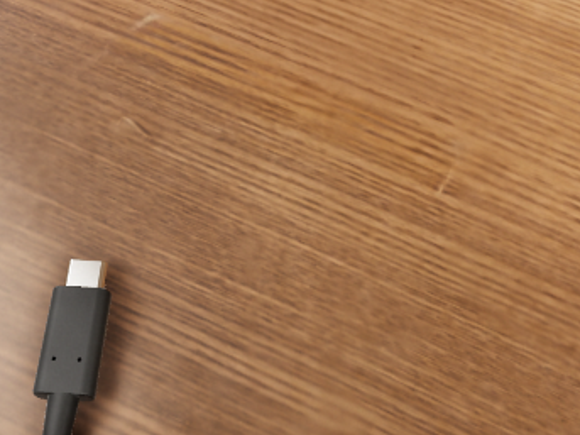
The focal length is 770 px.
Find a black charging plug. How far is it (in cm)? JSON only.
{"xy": [80, 363], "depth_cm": 15.1}
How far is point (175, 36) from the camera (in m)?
0.20
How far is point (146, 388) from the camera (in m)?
0.16
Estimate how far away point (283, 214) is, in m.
0.18
